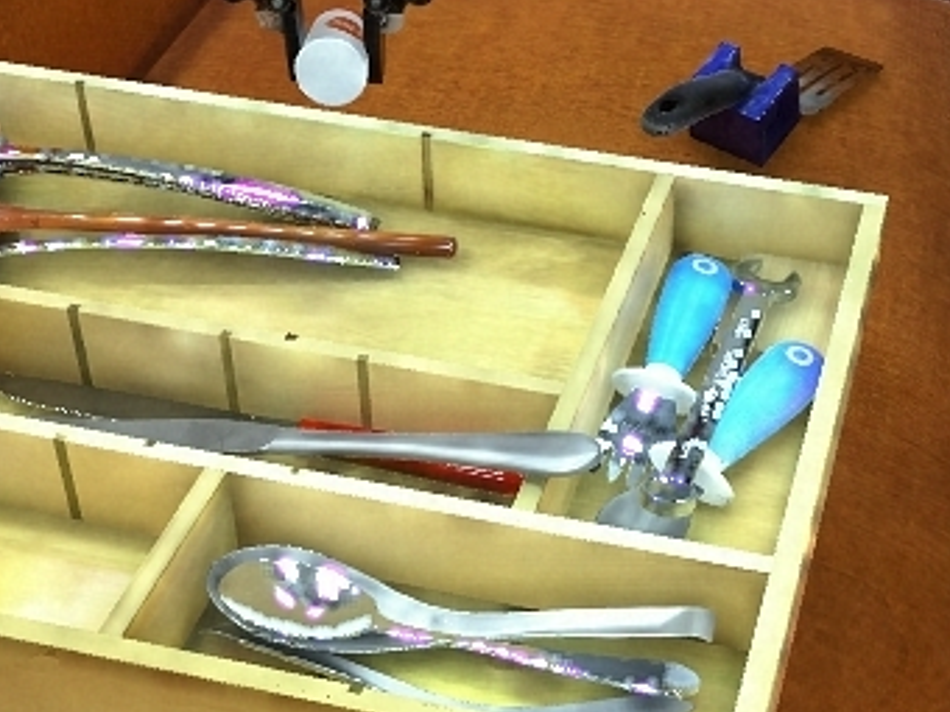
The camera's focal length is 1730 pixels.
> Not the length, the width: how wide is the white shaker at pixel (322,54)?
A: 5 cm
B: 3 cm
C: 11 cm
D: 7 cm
B
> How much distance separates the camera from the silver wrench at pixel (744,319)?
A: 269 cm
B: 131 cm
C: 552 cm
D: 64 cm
D
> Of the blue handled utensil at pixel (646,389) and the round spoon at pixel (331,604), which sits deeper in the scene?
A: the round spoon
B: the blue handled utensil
B
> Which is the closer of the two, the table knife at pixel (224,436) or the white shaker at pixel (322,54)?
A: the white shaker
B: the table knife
B
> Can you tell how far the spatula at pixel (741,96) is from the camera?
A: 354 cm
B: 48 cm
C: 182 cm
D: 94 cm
D
